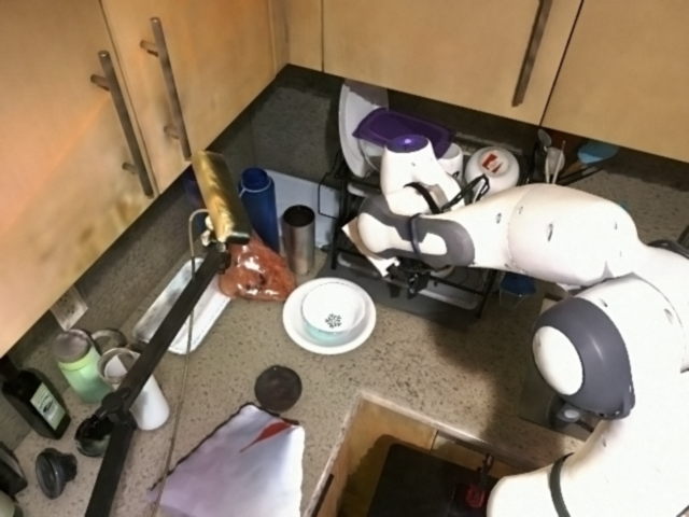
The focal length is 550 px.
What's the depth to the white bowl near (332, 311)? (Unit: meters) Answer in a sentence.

It's about 1.39 m away.

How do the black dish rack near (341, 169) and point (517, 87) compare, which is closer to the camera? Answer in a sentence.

Point (517, 87) is nearer the lens.

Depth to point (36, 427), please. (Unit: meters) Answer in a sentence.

I'd say 1.13 m.

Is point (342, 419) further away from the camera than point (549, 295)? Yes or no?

No.

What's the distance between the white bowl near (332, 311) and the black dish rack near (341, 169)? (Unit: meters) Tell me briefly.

approx 0.36 m

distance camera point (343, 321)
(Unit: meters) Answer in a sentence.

Point (343, 321) sits about 1.37 m away.

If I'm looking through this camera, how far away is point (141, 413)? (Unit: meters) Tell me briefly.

1.13 m from the camera.

